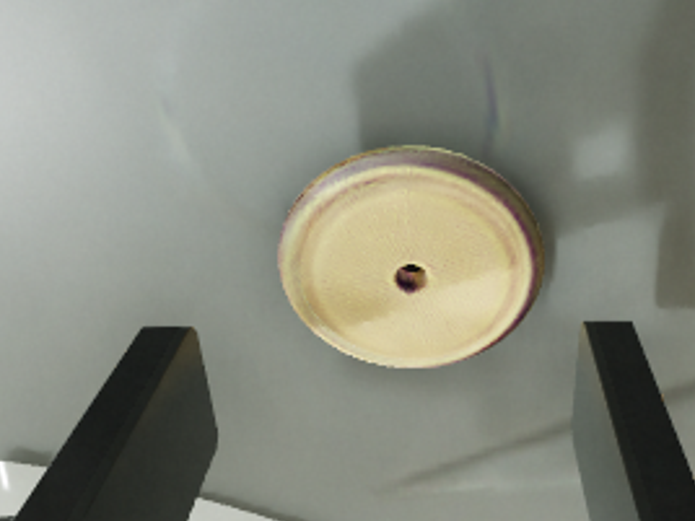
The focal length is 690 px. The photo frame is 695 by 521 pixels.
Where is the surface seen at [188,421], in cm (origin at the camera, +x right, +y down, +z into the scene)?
(-2.0, 2.0, 9.5)

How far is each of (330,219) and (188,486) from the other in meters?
0.040

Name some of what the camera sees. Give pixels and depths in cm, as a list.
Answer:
- tan disc (483, 216): 9.8 cm

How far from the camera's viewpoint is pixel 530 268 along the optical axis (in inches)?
4.10

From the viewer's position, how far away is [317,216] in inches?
4.03

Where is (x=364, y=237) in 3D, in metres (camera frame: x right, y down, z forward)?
(0.003, -0.004, 0.103)

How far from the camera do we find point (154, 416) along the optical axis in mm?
85

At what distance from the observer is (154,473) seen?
3.38 inches

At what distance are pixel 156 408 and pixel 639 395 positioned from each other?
0.056m

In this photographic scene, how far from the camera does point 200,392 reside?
0.327ft

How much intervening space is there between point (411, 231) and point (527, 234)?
0.058 feet

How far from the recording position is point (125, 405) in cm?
8.3

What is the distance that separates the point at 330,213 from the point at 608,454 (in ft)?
0.162

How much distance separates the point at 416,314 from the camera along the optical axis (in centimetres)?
11.0

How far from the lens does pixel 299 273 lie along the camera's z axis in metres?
0.109
